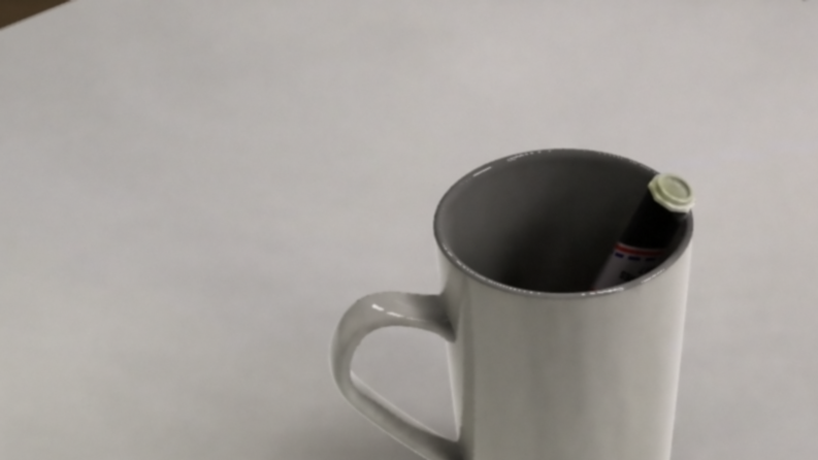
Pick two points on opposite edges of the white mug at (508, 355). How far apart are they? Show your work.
Actual size ≈ 11.5 cm
Opposite edges: (331, 336), (678, 374)
Size in the image = √((678 - 331)² + (374 - 336)²) = 349 px
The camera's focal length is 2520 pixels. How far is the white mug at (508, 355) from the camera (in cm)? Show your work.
Depth = focal length · actual size / size in the image = 2520 · 11.5 / 349 = 83.0 cm
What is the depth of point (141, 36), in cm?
115.2
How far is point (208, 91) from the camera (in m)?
1.116
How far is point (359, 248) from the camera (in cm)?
102.3
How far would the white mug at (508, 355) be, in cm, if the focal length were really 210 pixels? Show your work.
Depth = focal length · actual size / size in the image = 210 · 11.5 / 349 = 6.9 cm
